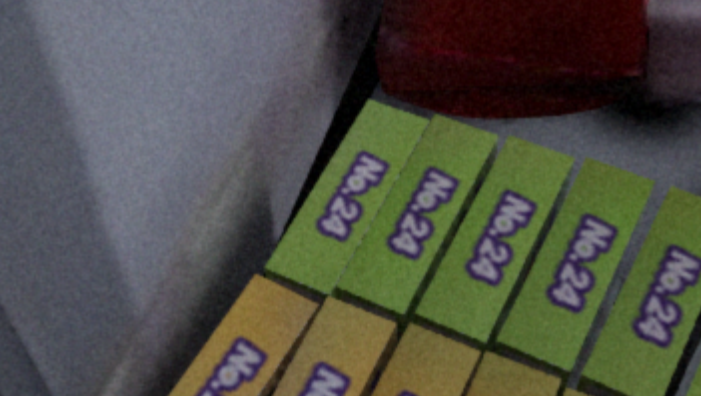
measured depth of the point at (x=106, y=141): 25.1 centimeters
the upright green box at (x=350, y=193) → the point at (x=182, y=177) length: 4.8 centimeters
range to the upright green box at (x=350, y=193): 32.0 centimeters
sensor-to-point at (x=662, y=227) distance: 31.1 centimeters
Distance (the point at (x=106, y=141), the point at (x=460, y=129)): 11.8 centimeters
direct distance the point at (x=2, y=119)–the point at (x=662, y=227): 18.2 centimeters
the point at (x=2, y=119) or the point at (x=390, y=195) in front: The point at (x=2, y=119)
